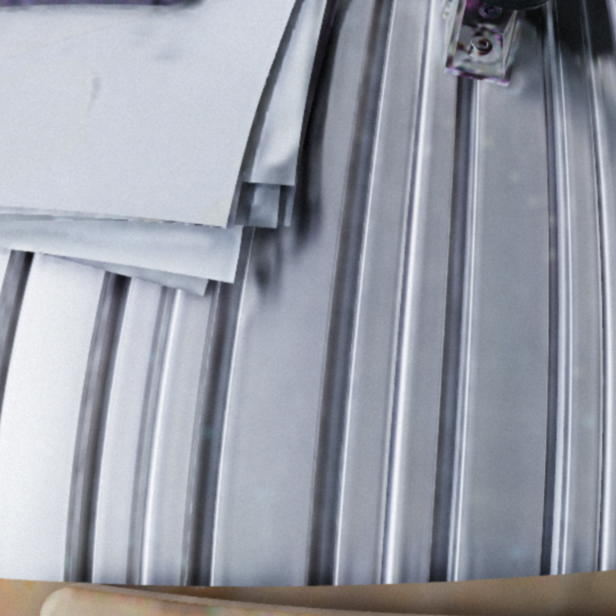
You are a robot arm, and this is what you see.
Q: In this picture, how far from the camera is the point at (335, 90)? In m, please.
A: The camera is 0.243 m from the point at (335, 90).
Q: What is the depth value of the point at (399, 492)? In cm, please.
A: It's 19.1 cm away.
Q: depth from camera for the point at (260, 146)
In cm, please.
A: Approximately 21.8 cm.
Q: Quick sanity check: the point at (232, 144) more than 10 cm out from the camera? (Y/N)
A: Y.
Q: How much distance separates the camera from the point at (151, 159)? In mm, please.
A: The camera is 208 mm from the point at (151, 159).
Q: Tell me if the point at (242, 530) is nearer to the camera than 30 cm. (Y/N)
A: Y.
